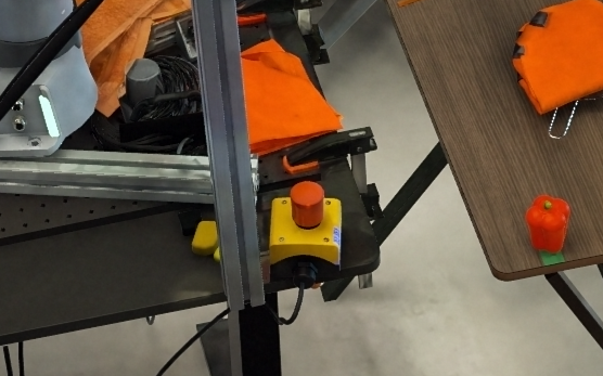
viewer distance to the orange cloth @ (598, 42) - 3.35 meters
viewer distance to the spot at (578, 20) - 3.38 meters
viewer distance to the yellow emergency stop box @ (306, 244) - 3.05 meters
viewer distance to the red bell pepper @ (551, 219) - 3.13 meters
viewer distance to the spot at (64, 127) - 3.16 meters
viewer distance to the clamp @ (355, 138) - 3.19 meters
